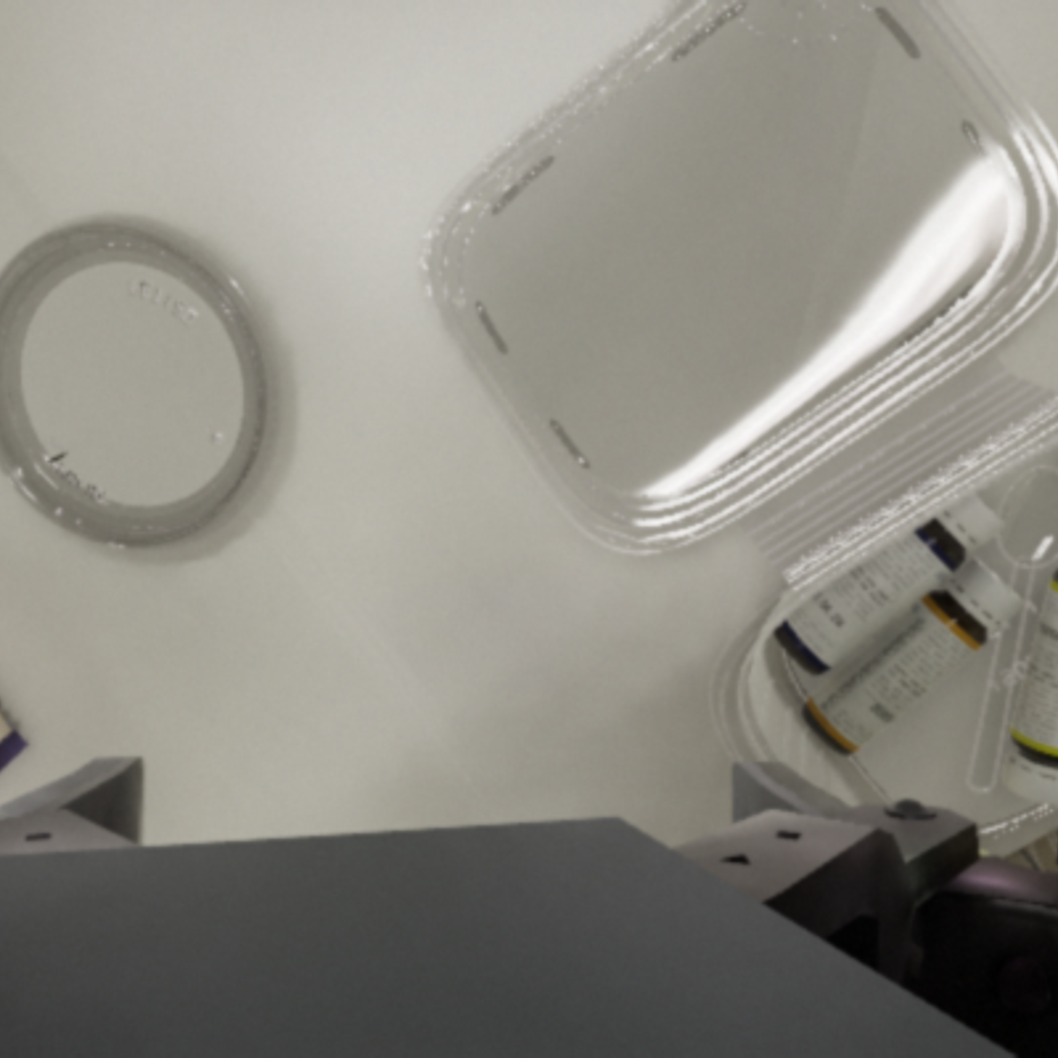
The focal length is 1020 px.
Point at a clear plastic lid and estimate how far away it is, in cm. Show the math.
Pixel: (160, 448)
Endpoints: (119, 204), (119, 563)
Size in pixels = 563 - 204 = 359 px
Real size: about 13.5 cm
Distance from the camera = focal length * real size / size in pixels = 1020 * 13.5 / 359 = 38.4 cm
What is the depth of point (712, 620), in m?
0.372
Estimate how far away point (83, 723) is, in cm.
43.9
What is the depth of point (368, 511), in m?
0.389
